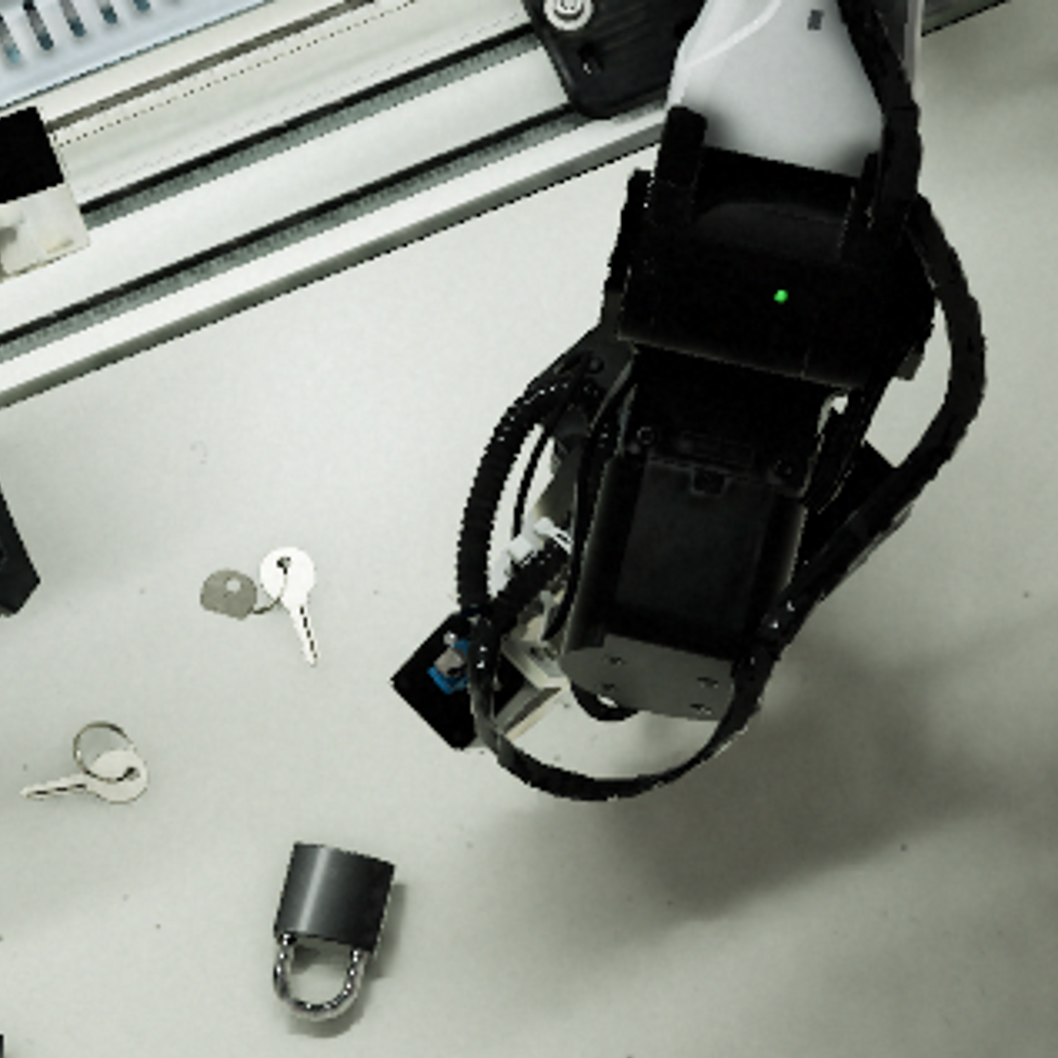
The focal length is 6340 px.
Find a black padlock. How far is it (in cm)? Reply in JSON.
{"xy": [325, 912], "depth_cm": 189.6}
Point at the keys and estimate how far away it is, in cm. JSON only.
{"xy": [292, 599], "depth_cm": 193.9}
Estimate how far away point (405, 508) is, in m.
1.948
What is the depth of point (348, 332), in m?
1.967
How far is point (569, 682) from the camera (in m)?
1.829
